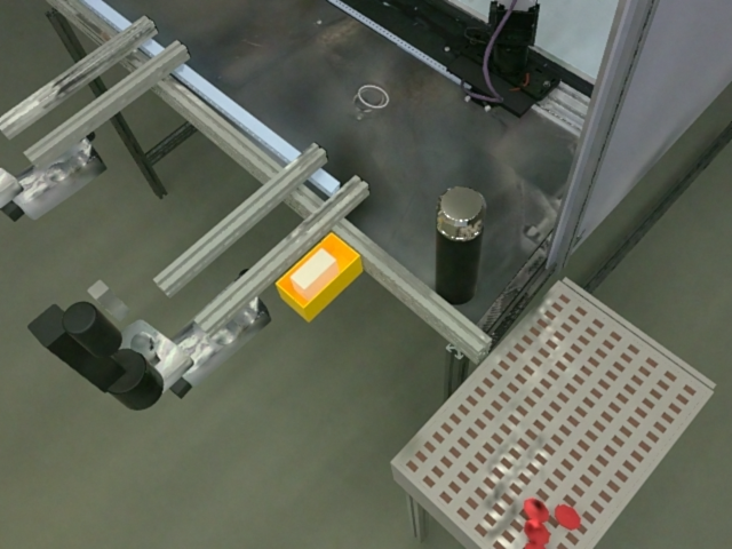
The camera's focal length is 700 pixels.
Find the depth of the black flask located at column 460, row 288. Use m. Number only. 1.1
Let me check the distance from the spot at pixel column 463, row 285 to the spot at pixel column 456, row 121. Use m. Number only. 0.4
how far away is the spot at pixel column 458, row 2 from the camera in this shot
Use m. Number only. 1.5
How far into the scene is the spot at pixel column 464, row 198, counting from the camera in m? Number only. 0.9
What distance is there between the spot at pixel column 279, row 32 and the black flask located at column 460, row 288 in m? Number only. 0.7
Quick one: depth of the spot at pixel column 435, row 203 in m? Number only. 1.2
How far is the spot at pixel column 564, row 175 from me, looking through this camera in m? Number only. 1.2
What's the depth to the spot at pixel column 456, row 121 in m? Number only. 1.3
